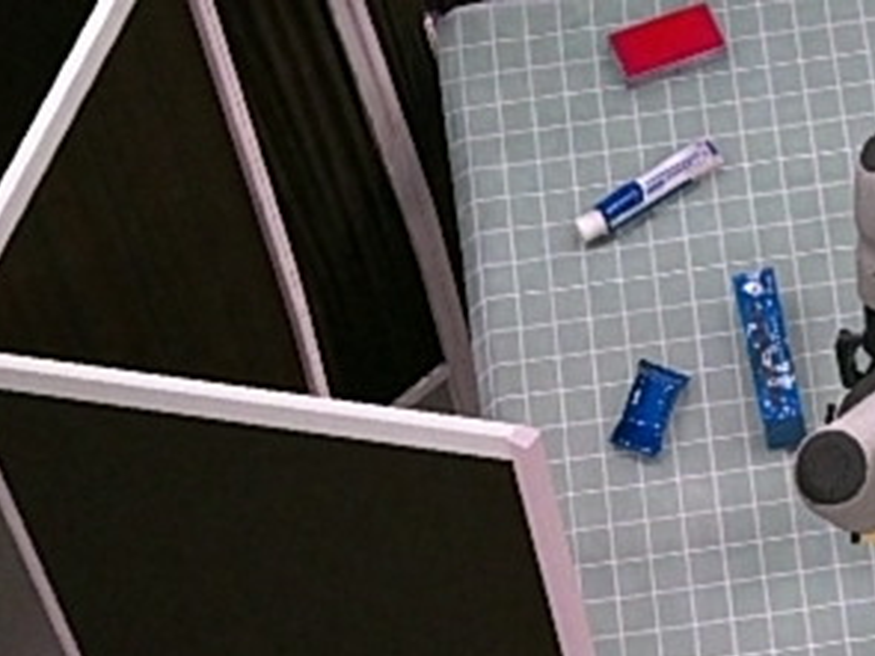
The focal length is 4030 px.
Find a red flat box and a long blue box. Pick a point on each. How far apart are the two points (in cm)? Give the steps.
Red flat box: pixel (680, 37), depth ~ 465.8 cm
Long blue box: pixel (763, 298), depth ~ 438.9 cm
Gap across the image ~ 34.4 cm
Depth gap = 465.8 - 438.9 = 26.9 cm
Distance = sqrt(gap across the image**2 + depth gap**2) = sqrt(34.4**2 + 26.9**2) = 43.7 cm
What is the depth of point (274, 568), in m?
3.338
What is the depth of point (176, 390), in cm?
314.5
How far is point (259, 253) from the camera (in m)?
3.804
